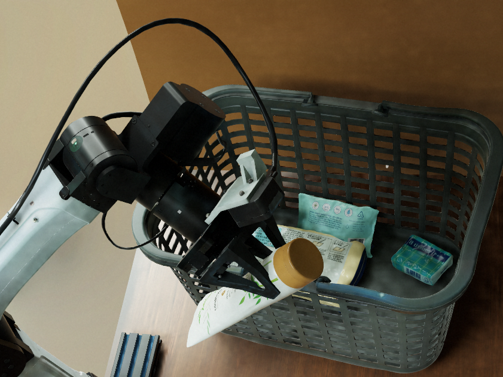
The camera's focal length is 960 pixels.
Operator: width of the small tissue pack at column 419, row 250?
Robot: I'd say 0.08 metres.
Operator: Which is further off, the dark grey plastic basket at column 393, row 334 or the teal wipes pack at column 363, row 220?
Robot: Probably the teal wipes pack.
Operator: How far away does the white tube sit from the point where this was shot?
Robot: Roughly 0.96 metres from the viewpoint.
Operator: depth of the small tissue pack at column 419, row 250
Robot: Maybe 1.39 metres.
